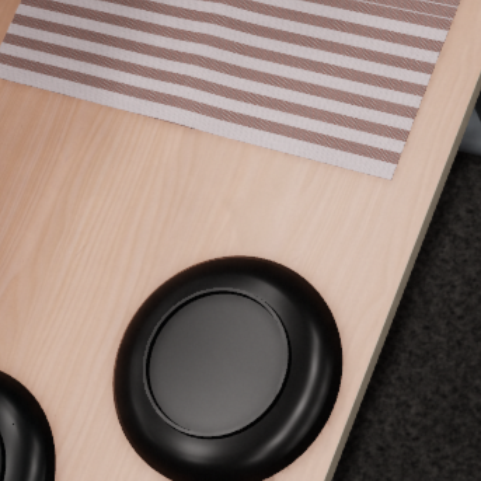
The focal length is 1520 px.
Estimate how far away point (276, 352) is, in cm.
128.4
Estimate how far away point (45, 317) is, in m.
1.408
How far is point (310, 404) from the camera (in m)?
1.262
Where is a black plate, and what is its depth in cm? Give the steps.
Location: (268, 342)
Edge pixels: (113, 368), (342, 368)
Size in the image = 342 - 113 = 229 px
Real size ≈ 20.6 cm
Depth = focal length · real size / size in the image = 1520 · 20.6 / 229 = 136.7 cm
